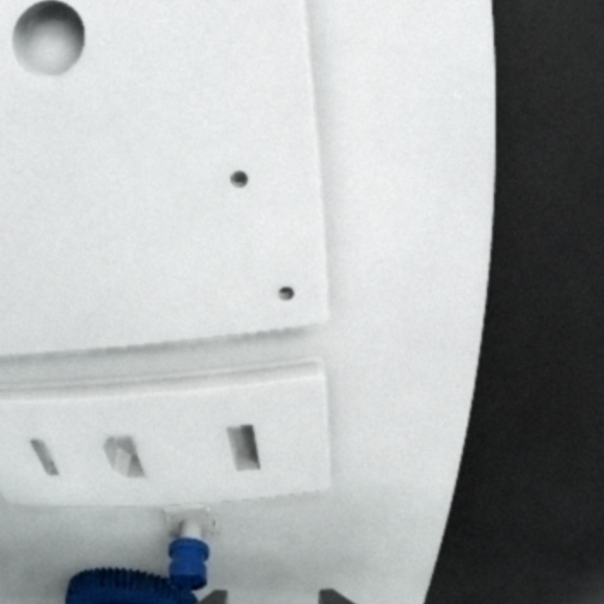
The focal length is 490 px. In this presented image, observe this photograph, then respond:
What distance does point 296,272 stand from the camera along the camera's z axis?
0.117 metres

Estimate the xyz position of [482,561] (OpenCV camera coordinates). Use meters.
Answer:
(0.097, 0.140, 0.229)

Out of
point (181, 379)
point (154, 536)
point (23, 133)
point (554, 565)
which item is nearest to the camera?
point (23, 133)

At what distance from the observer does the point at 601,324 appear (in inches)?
6.30

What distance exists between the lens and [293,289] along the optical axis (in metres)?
0.119

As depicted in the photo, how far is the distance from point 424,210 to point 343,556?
0.150 meters

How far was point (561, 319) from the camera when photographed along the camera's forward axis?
156 mm

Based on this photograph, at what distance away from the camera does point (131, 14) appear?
8.4cm

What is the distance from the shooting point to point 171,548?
0.154 metres

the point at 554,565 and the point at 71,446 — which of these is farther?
the point at 554,565

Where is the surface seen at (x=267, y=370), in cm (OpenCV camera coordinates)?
(-0.9, 1.9, 13.6)

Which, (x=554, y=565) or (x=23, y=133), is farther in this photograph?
(x=554, y=565)

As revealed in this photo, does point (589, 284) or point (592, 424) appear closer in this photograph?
point (589, 284)

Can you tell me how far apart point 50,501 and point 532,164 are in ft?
0.620

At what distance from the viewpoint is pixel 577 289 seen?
0.151m

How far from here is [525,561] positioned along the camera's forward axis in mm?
240

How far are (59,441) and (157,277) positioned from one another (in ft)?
0.218

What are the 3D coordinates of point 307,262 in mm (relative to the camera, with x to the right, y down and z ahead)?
(1, -9, 116)

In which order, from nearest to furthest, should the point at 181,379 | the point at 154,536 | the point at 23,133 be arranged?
the point at 23,133 < the point at 181,379 < the point at 154,536

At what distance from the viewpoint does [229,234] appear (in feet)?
0.362

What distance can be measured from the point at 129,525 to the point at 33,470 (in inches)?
1.84

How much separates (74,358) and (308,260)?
7.3cm

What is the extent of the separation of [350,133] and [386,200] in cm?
1.9
